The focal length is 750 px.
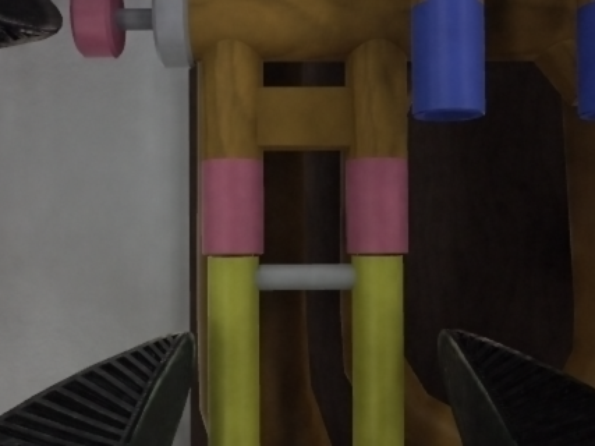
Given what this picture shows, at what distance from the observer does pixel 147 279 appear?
300mm

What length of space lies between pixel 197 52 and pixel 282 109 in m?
0.024

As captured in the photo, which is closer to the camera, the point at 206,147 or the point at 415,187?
the point at 206,147

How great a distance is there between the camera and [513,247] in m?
0.288

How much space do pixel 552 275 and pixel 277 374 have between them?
0.137 meters

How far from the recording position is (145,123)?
301 mm

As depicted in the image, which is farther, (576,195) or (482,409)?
(576,195)

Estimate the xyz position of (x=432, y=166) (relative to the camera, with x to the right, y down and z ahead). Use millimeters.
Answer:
(52, -22, 289)

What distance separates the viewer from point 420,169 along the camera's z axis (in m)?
0.289

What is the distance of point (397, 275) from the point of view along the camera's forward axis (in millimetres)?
173

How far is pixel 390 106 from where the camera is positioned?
0.171 metres

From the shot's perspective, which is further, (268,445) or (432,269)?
(432,269)

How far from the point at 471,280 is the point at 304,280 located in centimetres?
13.1

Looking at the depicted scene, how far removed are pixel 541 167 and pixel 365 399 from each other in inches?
6.02

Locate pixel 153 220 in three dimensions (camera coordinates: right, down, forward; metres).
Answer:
(-0.057, -0.001, 0.300)

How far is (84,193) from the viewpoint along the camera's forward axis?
30.1 cm

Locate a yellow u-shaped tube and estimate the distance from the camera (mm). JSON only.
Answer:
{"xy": [371, 340], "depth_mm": 172}

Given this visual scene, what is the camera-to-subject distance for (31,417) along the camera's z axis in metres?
0.137
